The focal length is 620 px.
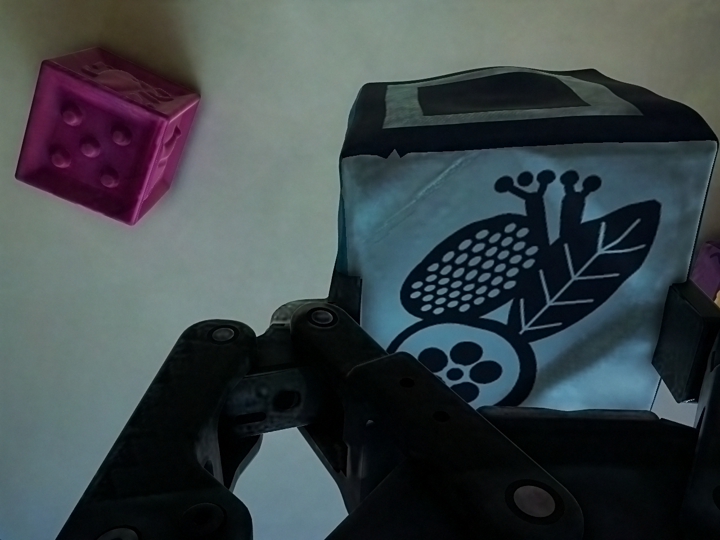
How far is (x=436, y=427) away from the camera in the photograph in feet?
0.286

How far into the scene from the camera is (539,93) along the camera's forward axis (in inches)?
6.44

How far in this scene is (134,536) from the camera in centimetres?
7.4

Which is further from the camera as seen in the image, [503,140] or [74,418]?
[74,418]

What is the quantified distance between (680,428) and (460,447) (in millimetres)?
39

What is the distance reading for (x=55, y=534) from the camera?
451mm

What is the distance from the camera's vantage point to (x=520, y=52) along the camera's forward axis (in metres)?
0.289

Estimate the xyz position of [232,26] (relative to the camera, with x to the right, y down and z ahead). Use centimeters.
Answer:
(-5.9, -11.3, 28.7)

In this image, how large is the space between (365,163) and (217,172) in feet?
0.669

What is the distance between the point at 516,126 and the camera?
0.445 ft

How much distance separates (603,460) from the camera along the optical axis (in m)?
0.091

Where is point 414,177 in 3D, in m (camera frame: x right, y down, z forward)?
(0.012, -0.020, 0.134)

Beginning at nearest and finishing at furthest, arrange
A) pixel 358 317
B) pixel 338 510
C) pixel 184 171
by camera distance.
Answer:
pixel 358 317 < pixel 184 171 < pixel 338 510

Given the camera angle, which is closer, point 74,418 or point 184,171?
point 184,171

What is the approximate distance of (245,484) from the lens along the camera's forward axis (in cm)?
42.2

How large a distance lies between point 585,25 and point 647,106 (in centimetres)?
16.5

